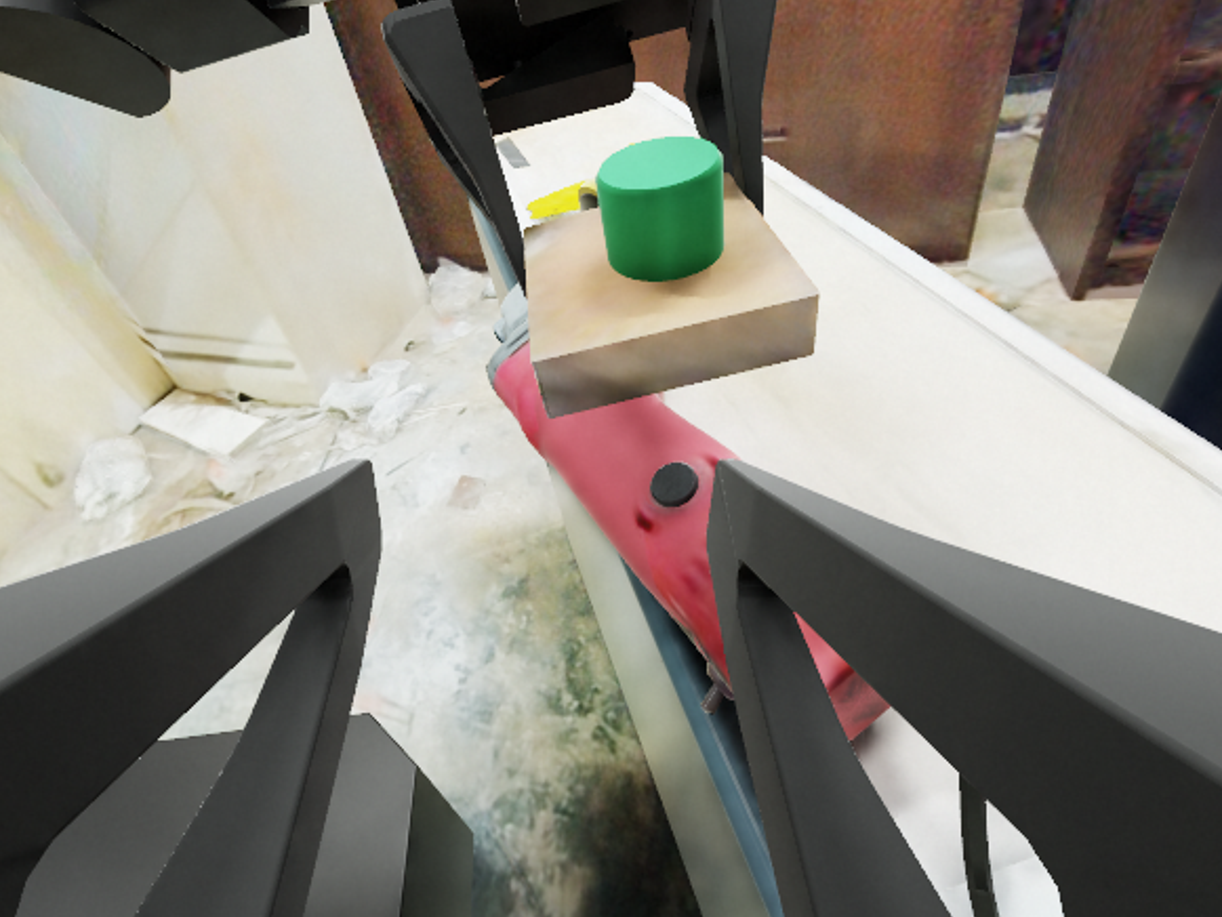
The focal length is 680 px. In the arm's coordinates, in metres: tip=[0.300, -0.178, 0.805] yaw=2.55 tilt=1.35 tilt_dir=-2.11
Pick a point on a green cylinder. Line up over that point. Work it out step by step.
Green cylinder: at (657, 217)
Spot straight below the gripper: below the picture
Offset right in the picture ≈ 0.025 m
Offset up in the picture ≈ 0.083 m
Picture right, in the arm's axes = (cos(yaw), sin(yaw)) = (cos(2.55), sin(2.55)) = (-0.830, 0.558)
Picture up, in the arm's axes = (-sin(yaw), cos(yaw)) = (-0.558, -0.830)
Move = offset right × picture right + offset up × picture up = 0.025 × (-0.830, 0.558) + 0.083 × (-0.558, -0.830) = (-0.067, -0.055) m
Goal = tip + move = (0.300, -0.178) + (-0.067, -0.055) = (0.233, -0.233) m
Length of the move = √((-0.067)² + (-0.055)²) = 0.087 m
Lined up before moving (within 0.02 m)? 0.087 ≥ 0.02, so no
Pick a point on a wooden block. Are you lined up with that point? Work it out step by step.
Wooden block: at (754, 287)
Spot straight below the gripper: below the picture
Offset right in the picture ≈ 0.044 m
Offset up in the picture ≈ 0.076 m
Picture right, in the arm's axes = (cos(yaw), sin(yaw)) = (cos(2.55), sin(2.55)) = (-0.830, 0.558)
Picture up, in the arm's axes = (-sin(yaw), cos(yaw)) = (-0.558, -0.830)
Move = offset right × picture right + offset up × picture up = 0.044 × (-0.830, 0.558) + 0.076 × (-0.558, -0.830) = (-0.079, -0.039) m
Goal = tip + move = (0.300, -0.178) + (-0.079, -0.039) = (0.221, -0.217) m
Length of the move = √((-0.079)² + (-0.039)²) = 0.088 m
Lined up (within 0.02 m)? 0.088 ≥ 0.02, so no
